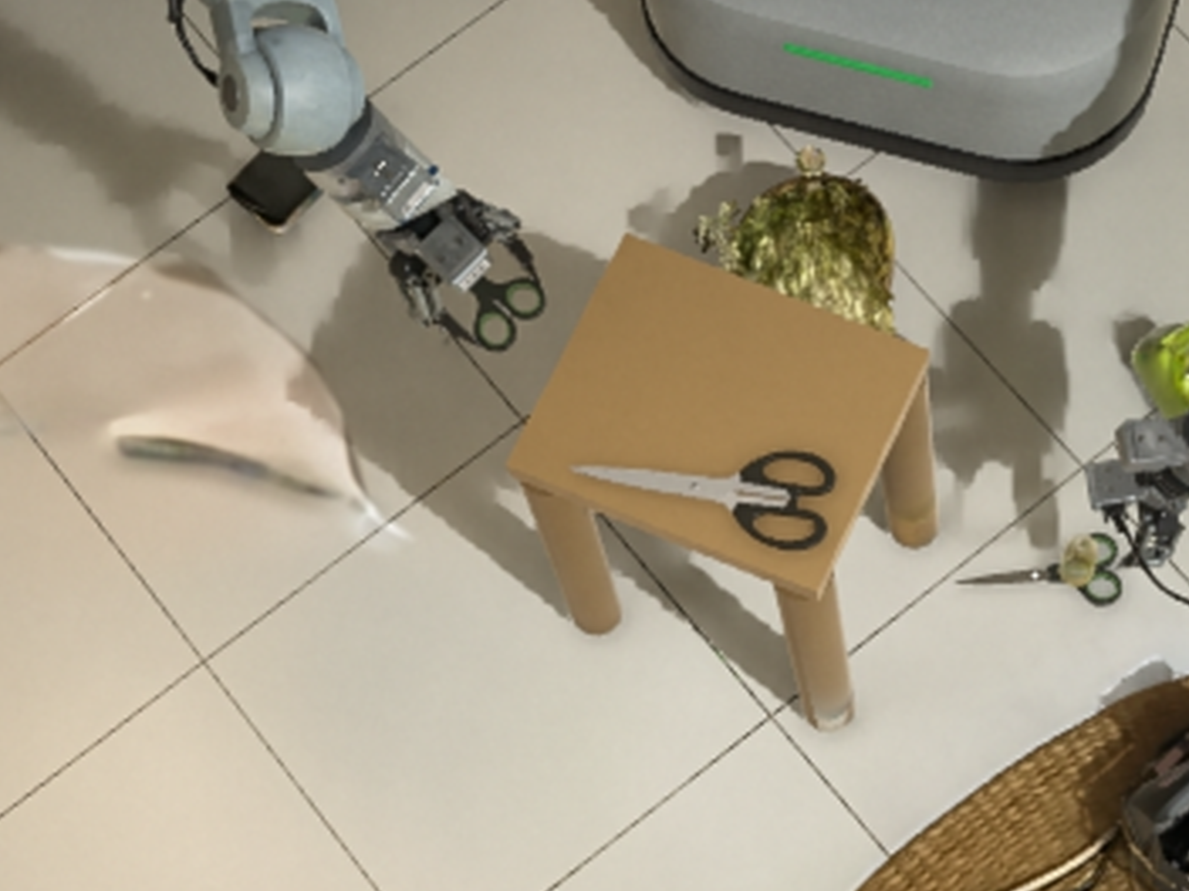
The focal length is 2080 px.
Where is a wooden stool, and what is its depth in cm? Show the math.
Location: (754, 362)
Edge pixels: (537, 398), (850, 530)
Apparent size = sqrt((850 - 537)**2 + (530 - 398)**2) = 340 px
Real size ~ 29.9 cm
Depth = focal length * real size / apparent size = 2080 * 29.9 / 340 = 182.9 cm
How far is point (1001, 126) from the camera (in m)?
2.189
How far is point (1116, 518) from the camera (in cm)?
194.9
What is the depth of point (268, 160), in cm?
237.2
